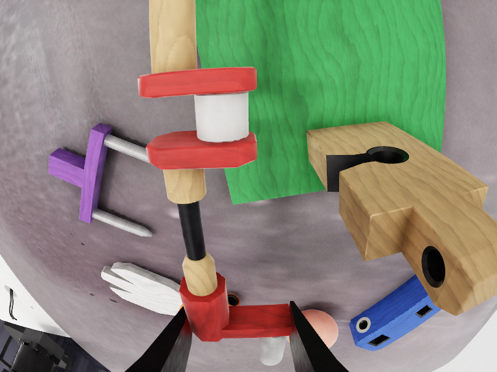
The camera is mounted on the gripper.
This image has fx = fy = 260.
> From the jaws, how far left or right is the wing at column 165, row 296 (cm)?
Probably 6 cm to the left.
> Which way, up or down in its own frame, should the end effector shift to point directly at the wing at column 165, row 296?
Shift down.
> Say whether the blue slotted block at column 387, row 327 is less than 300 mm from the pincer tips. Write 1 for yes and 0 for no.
1
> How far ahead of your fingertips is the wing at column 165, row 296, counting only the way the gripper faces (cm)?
Approximately 5 cm.
